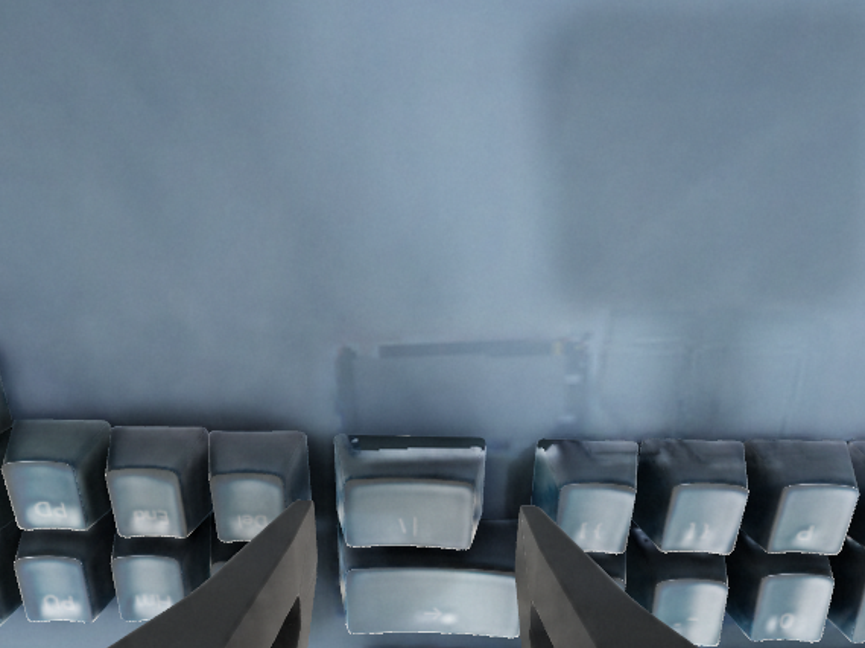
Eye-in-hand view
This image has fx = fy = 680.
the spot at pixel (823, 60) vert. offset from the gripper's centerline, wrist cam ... Up: 7.3cm.
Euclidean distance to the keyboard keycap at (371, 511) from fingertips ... 1.0cm.
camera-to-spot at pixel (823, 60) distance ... 9.7cm.
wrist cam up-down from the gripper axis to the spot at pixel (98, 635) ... Down: 4.4cm.
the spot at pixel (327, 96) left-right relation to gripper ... Left.
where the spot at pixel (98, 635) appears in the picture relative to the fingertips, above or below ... Below.
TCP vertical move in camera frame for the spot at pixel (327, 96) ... Up.
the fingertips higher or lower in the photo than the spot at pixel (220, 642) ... Higher.
